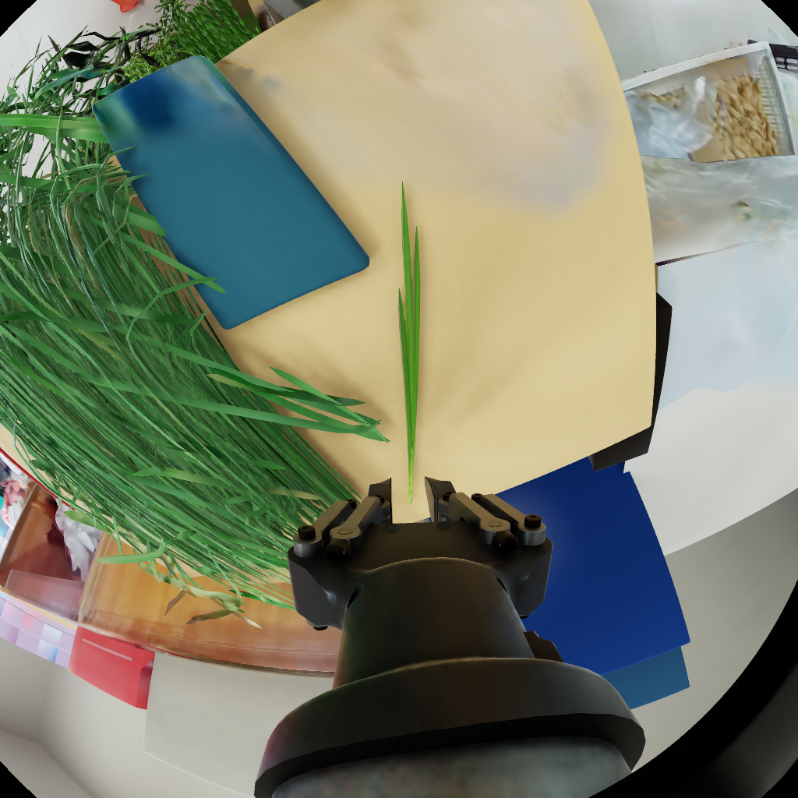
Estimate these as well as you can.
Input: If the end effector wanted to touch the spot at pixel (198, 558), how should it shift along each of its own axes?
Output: 6.4 inches to the left, 2.9 inches down, 0.3 inches forward.
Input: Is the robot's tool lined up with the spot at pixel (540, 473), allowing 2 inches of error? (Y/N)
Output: N.
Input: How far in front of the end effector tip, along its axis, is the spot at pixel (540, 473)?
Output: 1.9 inches.
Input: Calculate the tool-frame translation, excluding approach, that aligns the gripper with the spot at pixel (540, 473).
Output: 4.4 inches to the right, 0.6 inches down.
